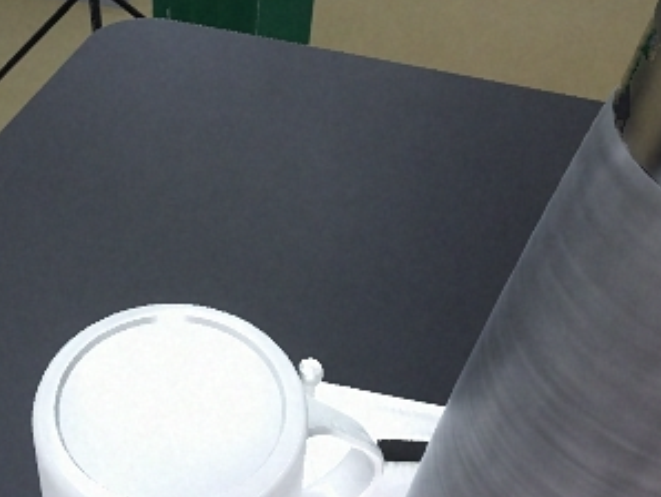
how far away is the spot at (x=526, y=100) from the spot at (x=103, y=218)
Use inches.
Just about 12.5 inches.

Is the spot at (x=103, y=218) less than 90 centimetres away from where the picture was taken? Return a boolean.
True

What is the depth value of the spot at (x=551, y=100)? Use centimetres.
60.1 centimetres or so.

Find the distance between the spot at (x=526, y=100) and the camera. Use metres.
Close to 0.597 metres.

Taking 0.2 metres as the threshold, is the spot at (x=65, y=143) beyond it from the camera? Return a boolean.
True

